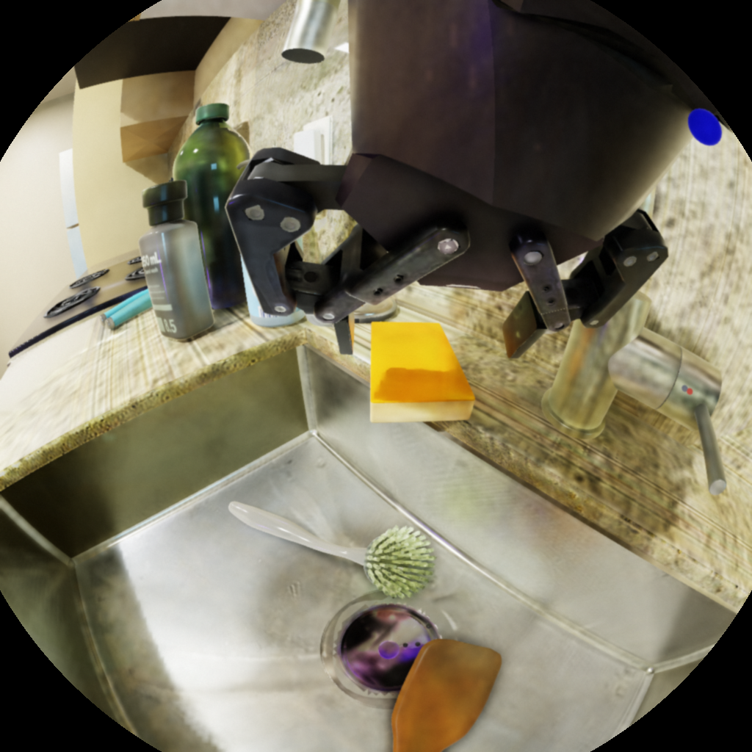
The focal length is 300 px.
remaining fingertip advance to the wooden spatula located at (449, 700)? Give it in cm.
5.0cm.
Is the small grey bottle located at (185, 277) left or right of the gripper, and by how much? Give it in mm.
Left: 225mm.
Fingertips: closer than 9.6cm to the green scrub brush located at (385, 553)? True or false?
False.
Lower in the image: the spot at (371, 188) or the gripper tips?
The gripper tips.
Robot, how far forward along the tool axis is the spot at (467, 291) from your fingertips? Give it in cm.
8.1cm.
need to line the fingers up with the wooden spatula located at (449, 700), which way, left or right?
Right.
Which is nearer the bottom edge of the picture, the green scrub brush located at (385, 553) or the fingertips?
The green scrub brush located at (385, 553).
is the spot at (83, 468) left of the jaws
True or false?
True.
